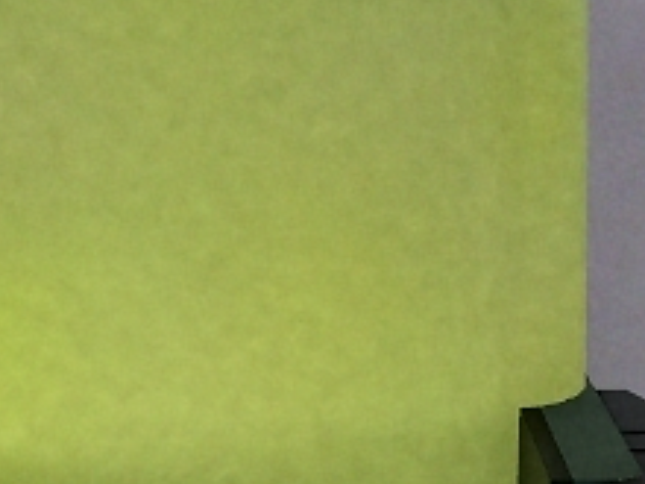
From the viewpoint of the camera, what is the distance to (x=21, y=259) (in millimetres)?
129

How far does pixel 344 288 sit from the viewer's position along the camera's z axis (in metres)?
0.13

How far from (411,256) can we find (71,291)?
0.03 metres

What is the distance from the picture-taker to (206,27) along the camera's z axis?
0.12 meters

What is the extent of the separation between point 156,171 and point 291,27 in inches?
0.58

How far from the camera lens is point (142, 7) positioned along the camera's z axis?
0.408 feet

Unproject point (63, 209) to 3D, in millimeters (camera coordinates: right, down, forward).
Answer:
(-19, -2, 128)

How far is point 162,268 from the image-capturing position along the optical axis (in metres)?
0.13

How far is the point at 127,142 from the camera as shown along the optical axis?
5.00 inches

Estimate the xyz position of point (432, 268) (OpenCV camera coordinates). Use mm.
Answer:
(8, 2, 130)

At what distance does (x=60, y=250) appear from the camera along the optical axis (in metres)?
0.13

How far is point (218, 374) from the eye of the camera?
5.18 inches

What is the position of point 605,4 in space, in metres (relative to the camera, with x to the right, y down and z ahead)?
(0.039, -0.033, 0.237)

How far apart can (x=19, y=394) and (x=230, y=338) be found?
17 mm

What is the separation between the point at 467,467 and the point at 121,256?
0.103 ft

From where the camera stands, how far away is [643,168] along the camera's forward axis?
0.797 ft

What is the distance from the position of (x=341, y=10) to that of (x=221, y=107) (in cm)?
1.1

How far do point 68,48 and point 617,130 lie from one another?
0.13 metres
